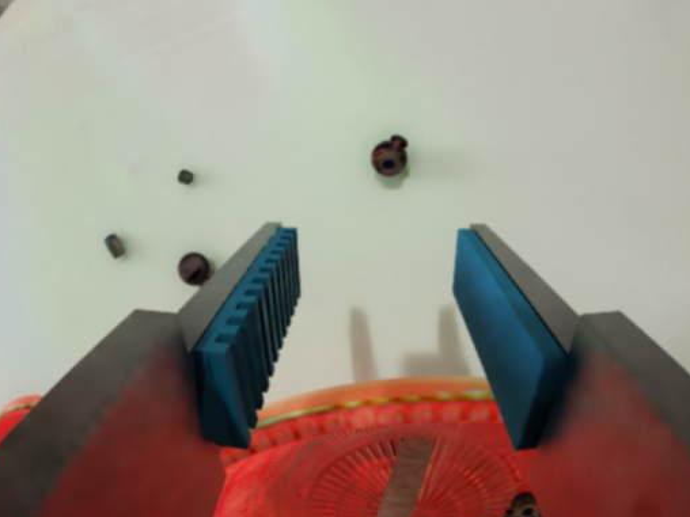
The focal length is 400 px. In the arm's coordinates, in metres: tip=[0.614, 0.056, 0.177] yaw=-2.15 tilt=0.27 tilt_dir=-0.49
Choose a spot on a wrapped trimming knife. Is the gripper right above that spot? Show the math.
Wrapped trimming knife: at (413, 462)
Going straight down, the gripper lands at: (378, 235)
Gap right in the picture ≈ 0.019 m
Gap up in the picture ≈ -0.107 m
Picture right, in the arm's axes = (cos(yaw), sin(yaw)) = (cos(-2.15), sin(-2.15)) = (-0.547, -0.837)
Picture up, in the arm's axes = (-sin(yaw), cos(yaw)) = (0.837, -0.547)
Move = gap right × picture right + gap up × picture up = 0.019 × (-0.547, -0.837) + (-0.107) × (0.837, -0.547) = (-0.100, 0.043) m
Target = tip + move = (0.614, 0.056) + (-0.100, 0.043) = (0.514, 0.099) m
Length of the move = √((-0.100)² + 0.043²) = 0.109 m
Lined up (within 0.02 m)? 0.109 ≥ 0.02, so no
